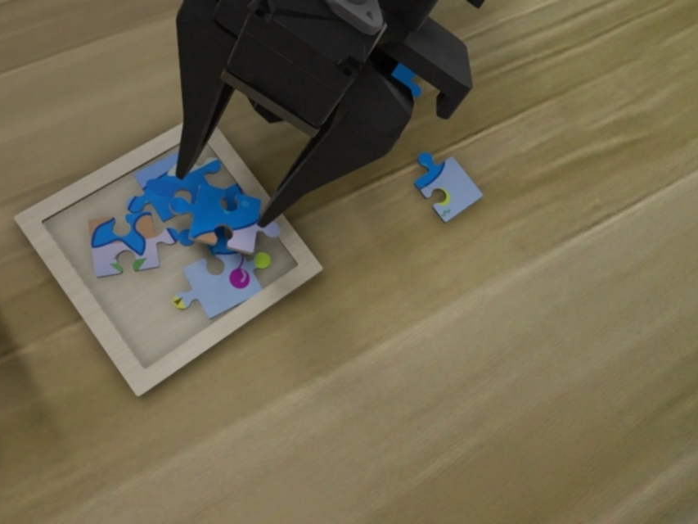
* **range to the wooden puzzle board @ column 175, row 334 (centimetres):** 32.2
* **depth reading for the surface at column 309, row 109 (centimetres):** 14.6
* **farther of the surface at column 484, row 40 and the surface at column 477, row 390:** surface at column 484, row 40
* **the surface at column 491, row 214 depth (centimetres):** 37.0
* **the surface at column 407, row 401 distance from lens (centimetres):** 33.3
* **depth at the surface at column 643, row 498 (centimetres):** 33.8
